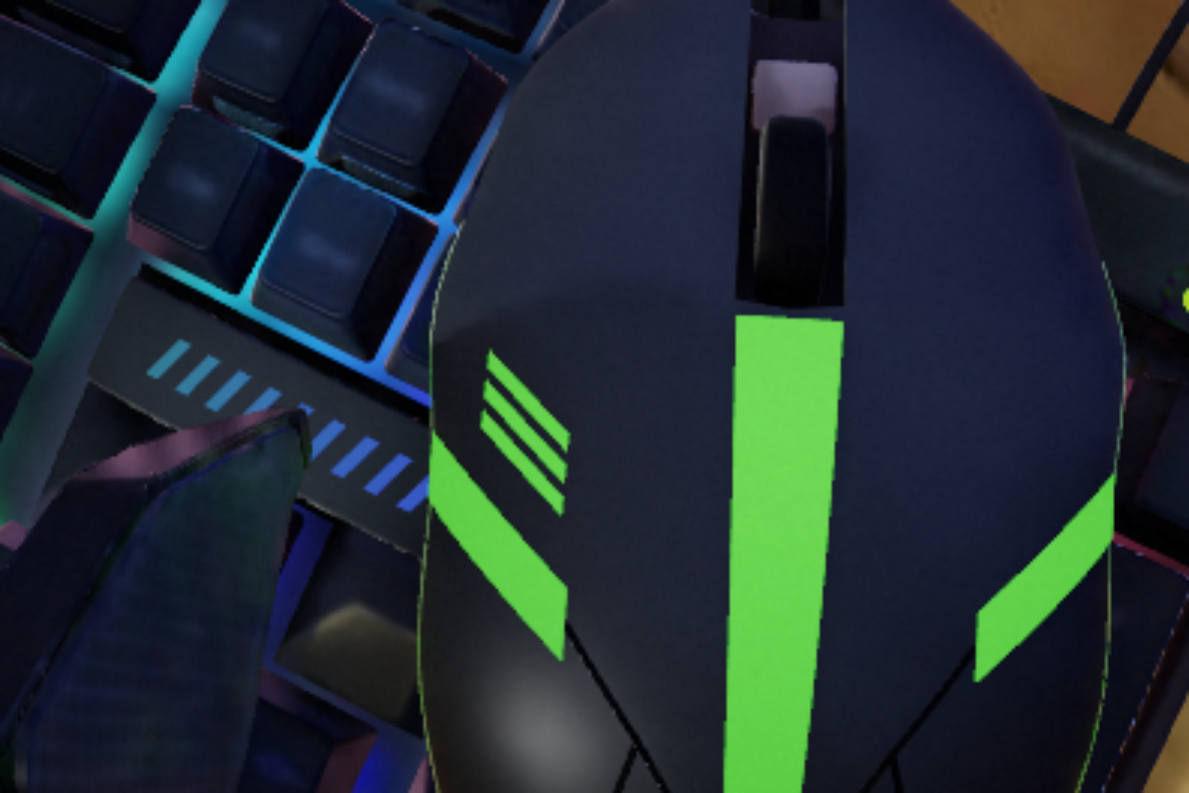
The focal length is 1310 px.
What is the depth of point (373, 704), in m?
0.152
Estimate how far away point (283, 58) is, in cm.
14.6
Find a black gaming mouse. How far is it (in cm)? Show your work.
Position in the image: (659, 476)
Endpoints: (429, 502), (1113, 531)
Apparent size = √((1113 − 429)² + (531 − 502)²) = 685 px
True size ≈ 5.9 cm
Depth = focal length × true size / apparent size = 1310 × 5.9 / 685 = 11.3 cm
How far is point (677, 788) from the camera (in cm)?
9.9
